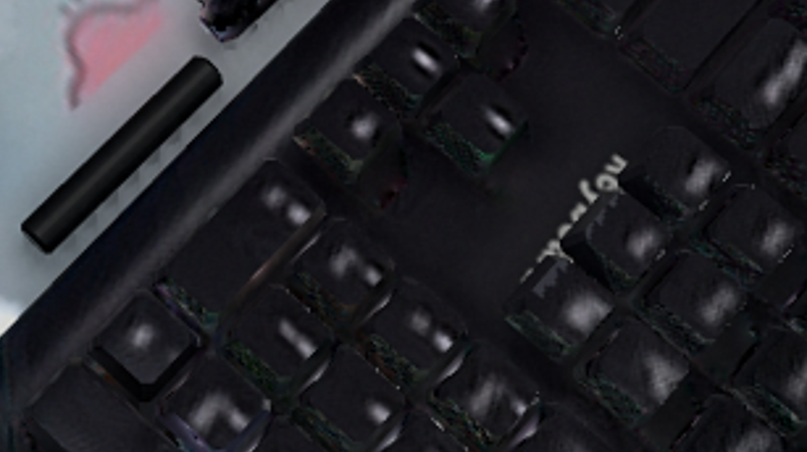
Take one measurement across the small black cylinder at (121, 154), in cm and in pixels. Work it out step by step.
Physical size ≈ 5.3 cm
Edge pixels: (31, 243), (212, 66)
Size in pixels = √((212 - 31)² + (243 - 66)²) = 253 px
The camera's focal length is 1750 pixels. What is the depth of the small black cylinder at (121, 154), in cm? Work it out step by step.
Distance = focal length × physical size / size in pixels = 1750 × 5.3 / 253 = 36.7 cm
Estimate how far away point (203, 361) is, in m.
0.345
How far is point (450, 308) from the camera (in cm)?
35.7
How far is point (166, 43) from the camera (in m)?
0.380
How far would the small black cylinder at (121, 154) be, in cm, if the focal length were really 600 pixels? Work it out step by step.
Distance = focal length × physical size / size in pixels = 600 × 5.3 / 253 = 12.6 cm
